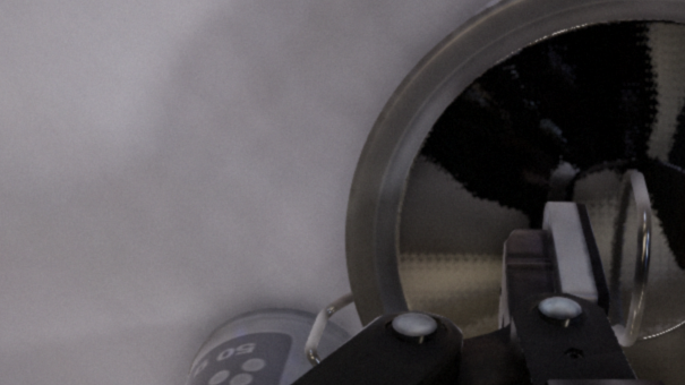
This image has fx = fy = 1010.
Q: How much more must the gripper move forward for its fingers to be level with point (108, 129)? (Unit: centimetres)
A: Looks like 4.7 centimetres.
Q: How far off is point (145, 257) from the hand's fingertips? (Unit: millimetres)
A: Estimated at 114 millimetres.
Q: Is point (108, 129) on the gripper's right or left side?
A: Looks like left.
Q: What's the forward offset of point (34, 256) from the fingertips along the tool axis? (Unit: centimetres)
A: Point (34, 256): 4.7 centimetres.
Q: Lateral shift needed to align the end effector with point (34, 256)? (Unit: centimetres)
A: Looks like 12.6 centimetres to the left.
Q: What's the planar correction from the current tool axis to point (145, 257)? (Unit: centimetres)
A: Move the gripper 10.1 centimetres to the left and 2.2 centimetres down.
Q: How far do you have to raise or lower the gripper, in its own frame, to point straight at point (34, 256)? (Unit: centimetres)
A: It's 2.2 centimetres down in the gripper's frame.
